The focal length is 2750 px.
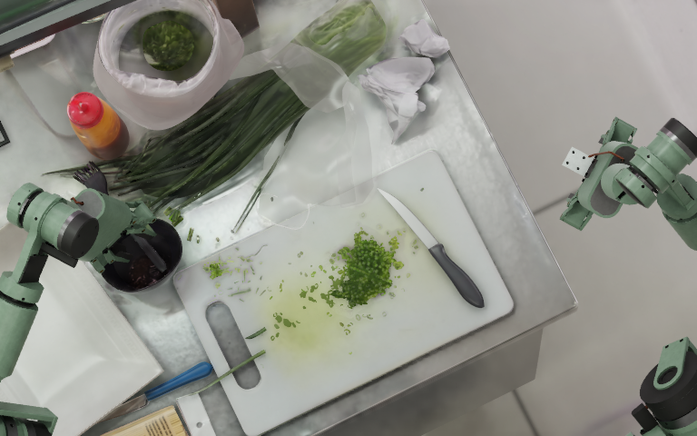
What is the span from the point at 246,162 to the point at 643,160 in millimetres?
653

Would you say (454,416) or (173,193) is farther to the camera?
(454,416)

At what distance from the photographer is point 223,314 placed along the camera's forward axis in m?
3.764

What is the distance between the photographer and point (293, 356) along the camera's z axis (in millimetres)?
3740

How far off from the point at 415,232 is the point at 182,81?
382 mm

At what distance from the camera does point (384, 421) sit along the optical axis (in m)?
4.131

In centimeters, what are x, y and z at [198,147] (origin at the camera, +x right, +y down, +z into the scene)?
(-20.5, -9.6, 375.5)

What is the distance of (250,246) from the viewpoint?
3.773 m

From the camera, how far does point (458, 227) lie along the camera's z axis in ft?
12.355

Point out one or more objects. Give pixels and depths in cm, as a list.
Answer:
- black basting brush [98, 183]: 379.0 cm
- orange squeeze bottle [103, 135]: 367.4 cm
- white cutting board [348, 360]: 373.5 cm
- small knife [176, 381]: 373.8 cm
- crumpled white paper [389, 81]: 376.7 cm

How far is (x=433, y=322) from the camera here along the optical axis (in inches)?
147.27

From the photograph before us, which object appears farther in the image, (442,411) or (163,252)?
(442,411)

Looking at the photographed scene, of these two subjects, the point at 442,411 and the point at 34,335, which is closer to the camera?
the point at 34,335

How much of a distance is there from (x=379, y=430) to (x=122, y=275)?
1.993ft

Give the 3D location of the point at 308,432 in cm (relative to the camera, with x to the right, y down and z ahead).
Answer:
(-5.5, 29.1, 372.6)

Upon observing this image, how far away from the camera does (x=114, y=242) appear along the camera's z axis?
363.9 centimetres

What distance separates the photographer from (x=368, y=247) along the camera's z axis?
3757 mm

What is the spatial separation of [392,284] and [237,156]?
0.275m
